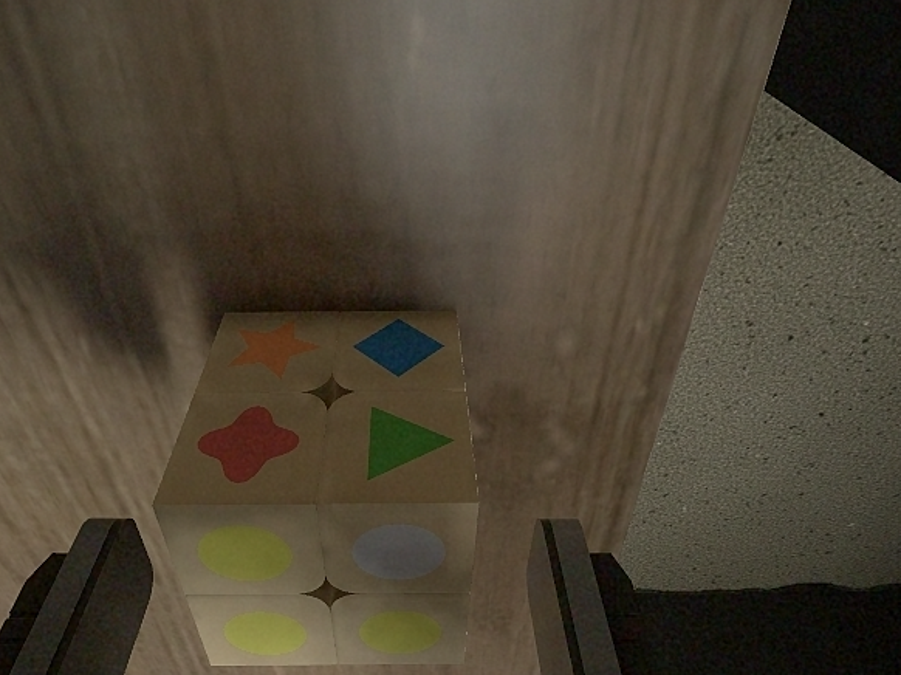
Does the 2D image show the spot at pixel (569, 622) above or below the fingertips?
Below

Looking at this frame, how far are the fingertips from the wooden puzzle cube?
Around 2.5 cm

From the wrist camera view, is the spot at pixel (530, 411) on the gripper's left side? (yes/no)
No

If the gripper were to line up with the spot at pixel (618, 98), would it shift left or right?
Right

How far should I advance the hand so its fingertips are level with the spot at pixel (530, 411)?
Around 3.9 cm

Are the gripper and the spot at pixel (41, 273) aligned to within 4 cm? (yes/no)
No

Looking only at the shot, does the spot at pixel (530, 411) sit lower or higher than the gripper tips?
Higher

